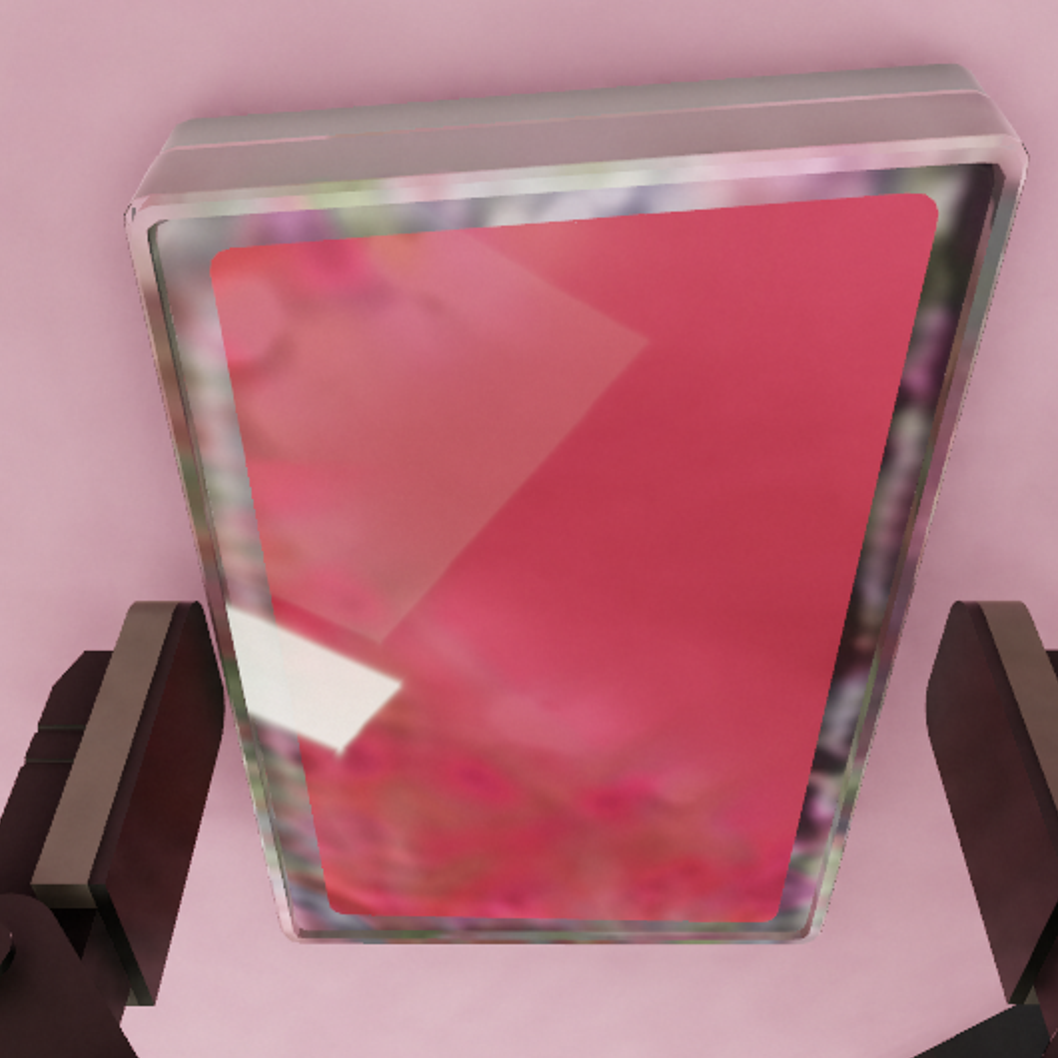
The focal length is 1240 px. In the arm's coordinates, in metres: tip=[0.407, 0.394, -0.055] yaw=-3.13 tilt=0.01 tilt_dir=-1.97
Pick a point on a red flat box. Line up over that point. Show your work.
Red flat box: at (761, 94)
Going straight down, the gripper lands at: (574, 591)
Gap right in the picture ≈ 0.016 m
Gap up in the picture ≈ 0.063 m
Picture right, in the arm's axes = (cos(yaw), sin(yaw)) = (cos(-3.13), sin(-3.13)) = (-1.000, -0.012)
Picture up, in the arm's axes = (-sin(yaw), cos(yaw)) = (0.012, -1.000)
Move = gap right * picture right + gap up * picture up = 0.016 * (-1.000, -0.012) + 0.063 * (0.012, -1.000) = (-0.015, -0.063) m
Goal = tip + move = (0.407, 0.394) + (-0.015, -0.063) = (0.392, 0.331) m
Length of the move = sqrt((-0.015)^2 + (-0.063)^2) = 0.065 m
Lined up already (within 0.02 m)? 0.065 >= 0.02, so no
